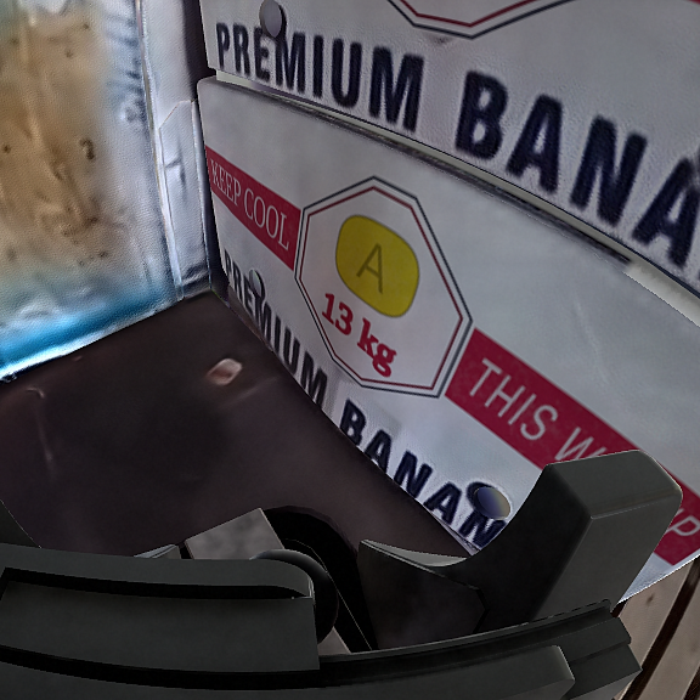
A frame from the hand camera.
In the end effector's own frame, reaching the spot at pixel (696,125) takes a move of 14.7 centimetres right, 15.5 centimetres up and 1.1 centimetres forward.
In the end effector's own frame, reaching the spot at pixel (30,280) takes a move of 22.6 centimetres left, 1.9 centimetres up and 29.6 centimetres forward.
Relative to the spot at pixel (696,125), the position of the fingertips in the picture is lower.
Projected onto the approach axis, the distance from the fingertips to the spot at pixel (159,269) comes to 38.5 centimetres.
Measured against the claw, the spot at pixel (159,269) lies left.
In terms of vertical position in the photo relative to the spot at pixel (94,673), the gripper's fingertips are further up.
